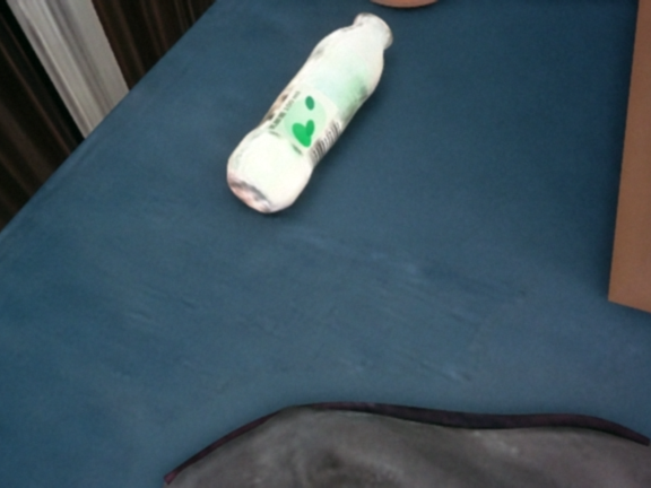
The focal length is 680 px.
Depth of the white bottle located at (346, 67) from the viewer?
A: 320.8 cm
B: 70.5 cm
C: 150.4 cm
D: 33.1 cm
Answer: D: 33.1 cm
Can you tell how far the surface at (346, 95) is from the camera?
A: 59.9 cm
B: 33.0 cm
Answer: B: 33.0 cm
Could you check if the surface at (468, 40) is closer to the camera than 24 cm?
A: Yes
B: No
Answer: B: No
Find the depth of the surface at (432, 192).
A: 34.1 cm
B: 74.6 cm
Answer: A: 34.1 cm
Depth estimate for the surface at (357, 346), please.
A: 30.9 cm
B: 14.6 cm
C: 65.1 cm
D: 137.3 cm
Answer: A: 30.9 cm
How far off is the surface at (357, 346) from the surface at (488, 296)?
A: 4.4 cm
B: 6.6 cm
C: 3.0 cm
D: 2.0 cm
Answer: B: 6.6 cm
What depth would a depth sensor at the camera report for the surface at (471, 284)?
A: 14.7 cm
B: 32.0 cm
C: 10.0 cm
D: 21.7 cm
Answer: B: 32.0 cm
